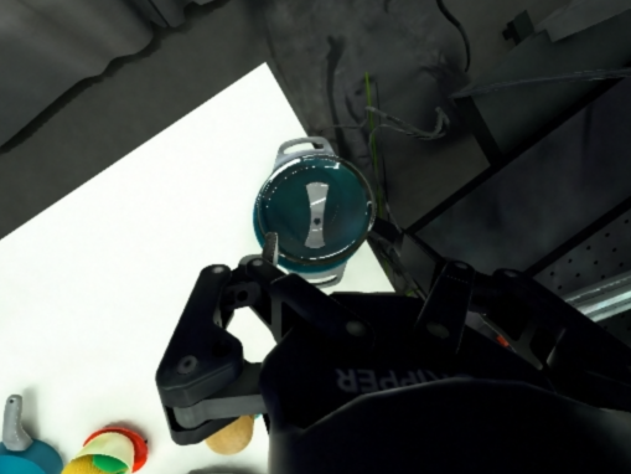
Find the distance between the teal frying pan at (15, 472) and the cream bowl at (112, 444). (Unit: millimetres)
The teal frying pan at (15, 472) and the cream bowl at (112, 444) sit about 198 mm from each other.

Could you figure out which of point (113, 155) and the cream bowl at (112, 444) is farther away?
In this photo, of point (113, 155) and the cream bowl at (112, 444), the more distant one is point (113, 155).

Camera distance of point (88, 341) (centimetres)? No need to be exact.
Seen from the camera, point (88, 341) lies at a depth of 29 cm.

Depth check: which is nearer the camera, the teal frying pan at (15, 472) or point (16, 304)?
Between the teal frying pan at (15, 472) and point (16, 304), the lens is nearest to point (16, 304).

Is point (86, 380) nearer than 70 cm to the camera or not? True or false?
true

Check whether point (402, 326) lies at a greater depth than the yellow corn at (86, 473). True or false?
false

